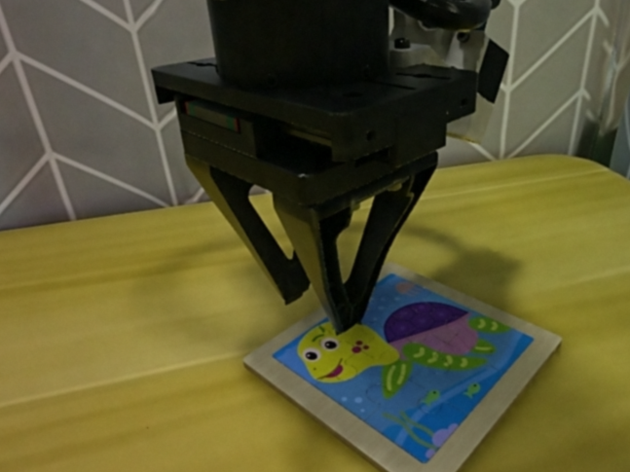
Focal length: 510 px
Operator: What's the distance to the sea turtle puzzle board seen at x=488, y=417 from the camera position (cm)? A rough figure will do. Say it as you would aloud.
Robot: twenty centimetres
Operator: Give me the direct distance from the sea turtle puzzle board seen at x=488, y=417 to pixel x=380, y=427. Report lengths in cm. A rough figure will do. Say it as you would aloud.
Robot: four centimetres
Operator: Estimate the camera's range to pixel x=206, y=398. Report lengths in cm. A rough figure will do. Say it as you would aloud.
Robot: twenty-three centimetres
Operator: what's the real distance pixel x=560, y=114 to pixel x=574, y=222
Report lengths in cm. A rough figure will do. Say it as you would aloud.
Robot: fifteen centimetres
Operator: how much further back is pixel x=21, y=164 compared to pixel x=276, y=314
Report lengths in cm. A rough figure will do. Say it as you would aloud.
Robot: ten centimetres
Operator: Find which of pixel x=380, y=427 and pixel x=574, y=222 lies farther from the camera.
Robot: pixel x=574, y=222
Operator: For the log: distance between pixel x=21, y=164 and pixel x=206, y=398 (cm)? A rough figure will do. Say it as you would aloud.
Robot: twenty-four centimetres
